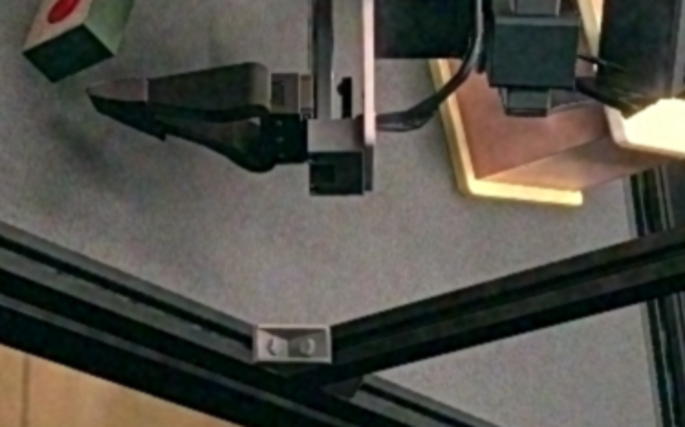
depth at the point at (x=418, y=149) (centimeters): 95.0
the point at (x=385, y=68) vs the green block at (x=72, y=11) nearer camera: green block at (x=72, y=11)
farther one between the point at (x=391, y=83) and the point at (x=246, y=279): point at (x=391, y=83)
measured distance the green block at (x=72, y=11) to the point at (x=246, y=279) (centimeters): 16.3
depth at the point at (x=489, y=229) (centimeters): 99.4
